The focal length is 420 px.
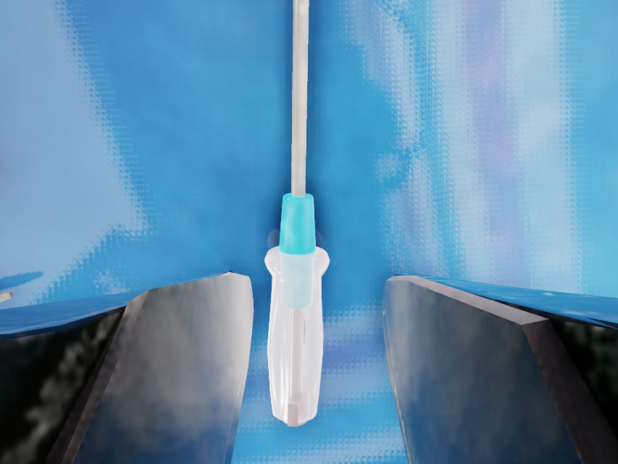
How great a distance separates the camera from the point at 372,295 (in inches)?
4.00

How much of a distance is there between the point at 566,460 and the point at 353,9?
8.3 cm

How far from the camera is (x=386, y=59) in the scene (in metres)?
0.087

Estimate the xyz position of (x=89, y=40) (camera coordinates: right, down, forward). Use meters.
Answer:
(-0.045, -0.039, 0.085)

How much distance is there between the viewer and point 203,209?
9.5 cm

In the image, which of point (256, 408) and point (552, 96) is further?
point (256, 408)

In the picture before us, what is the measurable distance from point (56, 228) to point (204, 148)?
1.55 inches

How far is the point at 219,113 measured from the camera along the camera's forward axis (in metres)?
0.090

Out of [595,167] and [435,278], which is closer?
[435,278]

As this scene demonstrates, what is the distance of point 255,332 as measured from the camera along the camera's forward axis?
0.341 feet

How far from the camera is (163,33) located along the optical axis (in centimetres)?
8.5

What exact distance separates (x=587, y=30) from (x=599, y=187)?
0.034 m

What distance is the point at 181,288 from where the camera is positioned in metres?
0.044

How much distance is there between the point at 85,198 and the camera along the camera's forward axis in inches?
3.72

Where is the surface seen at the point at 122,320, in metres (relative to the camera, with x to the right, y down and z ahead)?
(-0.016, 0.008, 0.036)

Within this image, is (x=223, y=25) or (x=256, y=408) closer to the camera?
(x=223, y=25)

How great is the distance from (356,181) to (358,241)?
14 mm

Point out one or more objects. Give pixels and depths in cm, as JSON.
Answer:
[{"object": "teal collared clear screwdriver", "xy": [298, 342], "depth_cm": 9.1}]
